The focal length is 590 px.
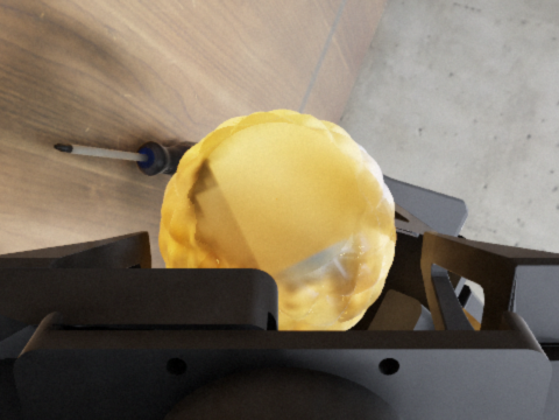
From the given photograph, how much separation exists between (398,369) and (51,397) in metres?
0.067

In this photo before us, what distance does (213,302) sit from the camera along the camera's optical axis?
0.122 meters

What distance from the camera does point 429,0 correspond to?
1027 millimetres

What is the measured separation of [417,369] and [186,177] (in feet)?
0.332

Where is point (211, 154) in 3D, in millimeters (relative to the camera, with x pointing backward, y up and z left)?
(-183, 17, 21)

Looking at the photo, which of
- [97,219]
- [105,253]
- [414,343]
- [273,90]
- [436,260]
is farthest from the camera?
[273,90]

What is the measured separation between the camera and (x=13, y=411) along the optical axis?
0.145m

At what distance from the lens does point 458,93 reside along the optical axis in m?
0.997

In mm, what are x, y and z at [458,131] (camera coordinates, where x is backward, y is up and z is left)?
(-990, 134, -304)

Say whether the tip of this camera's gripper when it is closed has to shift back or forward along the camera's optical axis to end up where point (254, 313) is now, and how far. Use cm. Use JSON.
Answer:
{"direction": "back", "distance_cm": 9.7}

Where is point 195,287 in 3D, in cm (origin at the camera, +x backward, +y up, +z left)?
(-12.8, -1.7, 1.8)

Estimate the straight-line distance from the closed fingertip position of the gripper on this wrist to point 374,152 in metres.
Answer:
0.832

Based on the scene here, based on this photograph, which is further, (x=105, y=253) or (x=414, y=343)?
(x=105, y=253)

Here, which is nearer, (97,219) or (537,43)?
(97,219)

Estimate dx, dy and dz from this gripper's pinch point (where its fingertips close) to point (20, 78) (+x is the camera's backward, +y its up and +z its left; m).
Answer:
(-0.133, 0.091, 0.155)

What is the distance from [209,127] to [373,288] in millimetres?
421

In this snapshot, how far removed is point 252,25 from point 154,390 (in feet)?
1.741

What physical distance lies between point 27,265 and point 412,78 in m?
0.961

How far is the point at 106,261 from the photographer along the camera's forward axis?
0.554ft

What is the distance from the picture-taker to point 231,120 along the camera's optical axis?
7.85 inches

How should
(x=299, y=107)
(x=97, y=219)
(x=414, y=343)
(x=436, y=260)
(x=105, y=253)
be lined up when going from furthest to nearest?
(x=299, y=107)
(x=97, y=219)
(x=436, y=260)
(x=105, y=253)
(x=414, y=343)

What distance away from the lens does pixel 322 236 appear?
17.5cm

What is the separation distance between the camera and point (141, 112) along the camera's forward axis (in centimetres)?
47.3

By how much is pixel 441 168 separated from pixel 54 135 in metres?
0.735

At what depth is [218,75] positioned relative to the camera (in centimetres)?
56.8

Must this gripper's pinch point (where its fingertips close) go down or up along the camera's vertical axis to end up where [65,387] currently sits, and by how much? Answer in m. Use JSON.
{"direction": "down", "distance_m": 0.020}

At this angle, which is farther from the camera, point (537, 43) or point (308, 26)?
point (537, 43)
